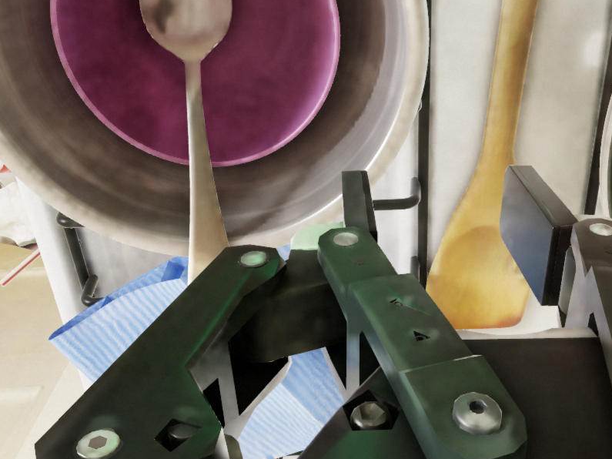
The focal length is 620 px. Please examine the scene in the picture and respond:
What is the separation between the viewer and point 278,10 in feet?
0.991

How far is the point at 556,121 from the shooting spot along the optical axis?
358mm

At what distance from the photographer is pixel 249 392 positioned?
12.0 centimetres

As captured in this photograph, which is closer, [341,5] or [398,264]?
[341,5]

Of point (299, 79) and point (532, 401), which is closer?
point (532, 401)

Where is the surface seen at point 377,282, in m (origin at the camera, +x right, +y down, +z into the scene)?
(0.012, 0.009, 0.104)

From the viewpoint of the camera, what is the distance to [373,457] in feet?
0.260

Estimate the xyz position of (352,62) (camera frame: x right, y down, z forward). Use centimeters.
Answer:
(2.2, -8.0, 29.6)

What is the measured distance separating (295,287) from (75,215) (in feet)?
0.566

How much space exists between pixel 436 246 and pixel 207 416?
0.333 metres

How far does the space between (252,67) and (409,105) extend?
11.1 centimetres

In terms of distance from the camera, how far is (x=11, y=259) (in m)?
1.370

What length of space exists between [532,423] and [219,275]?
0.060 meters

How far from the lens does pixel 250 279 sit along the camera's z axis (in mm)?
115

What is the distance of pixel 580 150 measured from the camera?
366mm

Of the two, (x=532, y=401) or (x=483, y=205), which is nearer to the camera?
(x=532, y=401)

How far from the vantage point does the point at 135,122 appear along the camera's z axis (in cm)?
29.5
